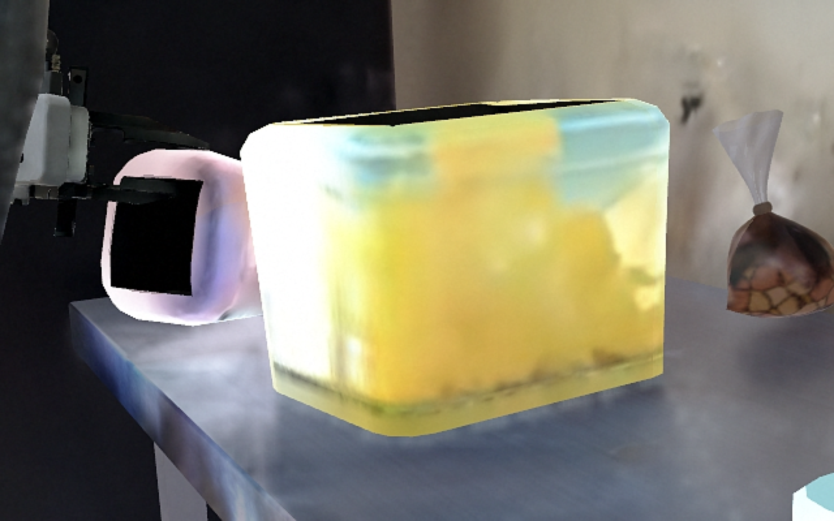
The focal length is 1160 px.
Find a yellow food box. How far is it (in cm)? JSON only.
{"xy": [467, 240], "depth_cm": 52.5}
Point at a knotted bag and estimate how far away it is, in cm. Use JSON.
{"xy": [757, 280], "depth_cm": 66.8}
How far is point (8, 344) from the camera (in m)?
0.907
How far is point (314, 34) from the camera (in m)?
0.963
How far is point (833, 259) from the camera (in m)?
0.668
